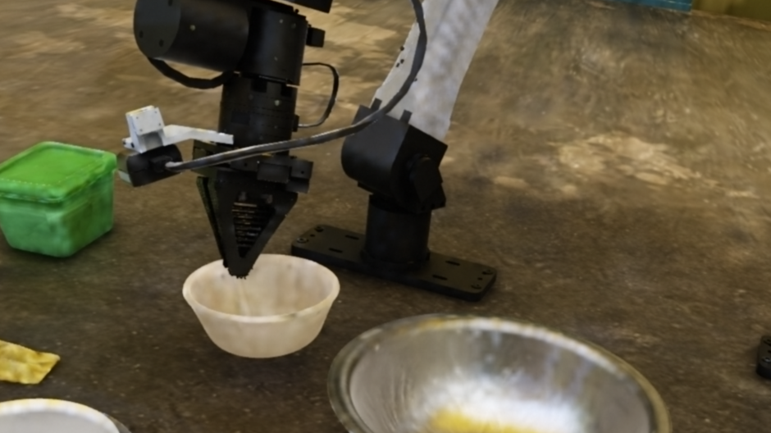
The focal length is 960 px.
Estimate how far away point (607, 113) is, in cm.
165.5
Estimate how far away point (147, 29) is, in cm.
67.6
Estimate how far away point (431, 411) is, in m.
0.700
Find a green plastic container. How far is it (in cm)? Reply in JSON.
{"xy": [44, 163], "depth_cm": 89.8}
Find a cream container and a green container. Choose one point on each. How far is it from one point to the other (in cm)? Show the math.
Cream container: at (278, 298), depth ≈ 78.2 cm
Green container: at (29, 225), depth ≈ 86.6 cm
Offset in the image plane ≈ 24.8 cm
Depth offset = 86.6 − 78.2 = 8.4 cm
Straight-line distance = √(offset in the image plane² + depth offset²) = √(24.8² + 8.4²) = 26.2 cm
